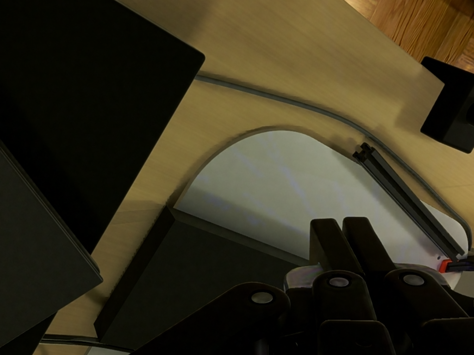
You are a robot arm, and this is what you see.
sideways and up-down fingertip shift to the spot at (131,344) = 12.8 cm to the left, 24.6 cm down.
sideways and up-down fingertip shift to the spot at (115,89) = 10.6 cm to the left, 1.6 cm up.
the spot at (90,186) left-right offset from the jaws = 12.8 cm to the left.
the spot at (90,186) ahead of fingertips along the gripper's axis = 20.9 cm.
the spot at (115,89) distance from lens = 36.0 cm.
forward gap from the jaw tips along the tool axis to the spot at (131,344) = 30.5 cm.
